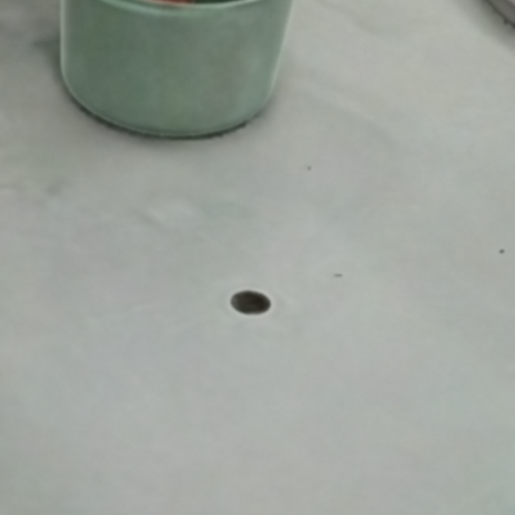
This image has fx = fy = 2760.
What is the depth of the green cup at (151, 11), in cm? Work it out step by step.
Physical size ≈ 11.9 cm
Edges: (61, 11), (290, 11)
Size in pixels = 290 − 61 = 229 px
Distance from the camera = focal length × physical size ÷ size in pixels = 2760 × 11.9 ÷ 229 = 143.4 cm
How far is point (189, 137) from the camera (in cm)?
143.9
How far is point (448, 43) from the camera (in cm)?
153.2
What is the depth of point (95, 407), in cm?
124.8
